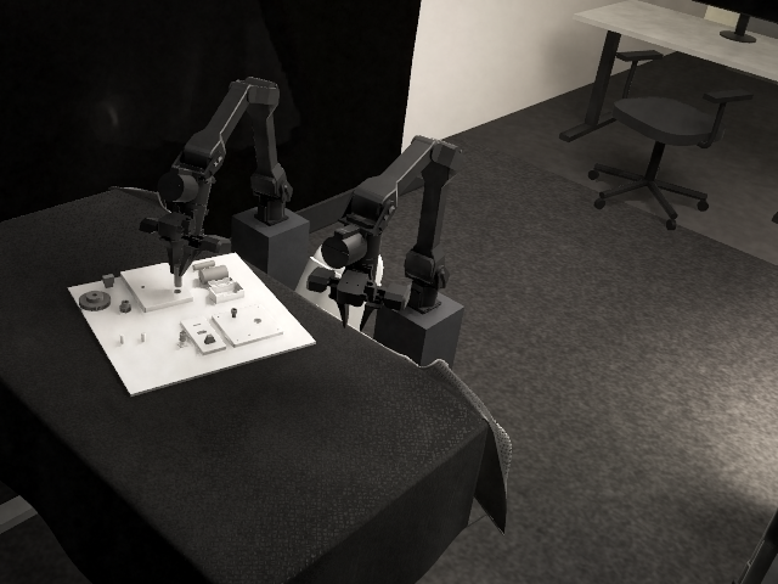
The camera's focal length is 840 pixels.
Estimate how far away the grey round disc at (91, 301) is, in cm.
165.3
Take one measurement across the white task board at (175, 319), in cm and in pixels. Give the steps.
Actual size ≈ 37.8 cm
Edges: (98, 342), (270, 293)
Size in pixels = sqrt((270 - 98)^2 + (342 - 293)^2) = 179 px
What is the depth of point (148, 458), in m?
1.390
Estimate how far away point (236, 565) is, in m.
1.230
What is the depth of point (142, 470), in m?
1.365
